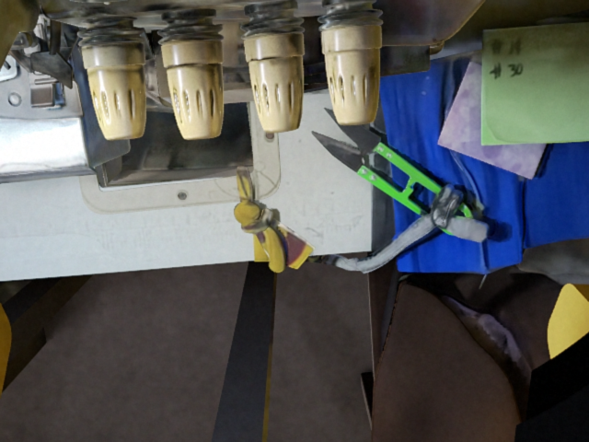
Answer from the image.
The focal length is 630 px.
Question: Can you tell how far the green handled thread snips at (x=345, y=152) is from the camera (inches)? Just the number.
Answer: 16.1

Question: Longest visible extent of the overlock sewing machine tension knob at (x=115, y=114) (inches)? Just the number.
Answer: 1.3

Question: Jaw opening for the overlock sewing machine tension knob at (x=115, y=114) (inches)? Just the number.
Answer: 0.8

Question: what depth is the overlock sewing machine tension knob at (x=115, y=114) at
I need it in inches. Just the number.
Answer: 8.9

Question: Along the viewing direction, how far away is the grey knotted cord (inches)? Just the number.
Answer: 15.9

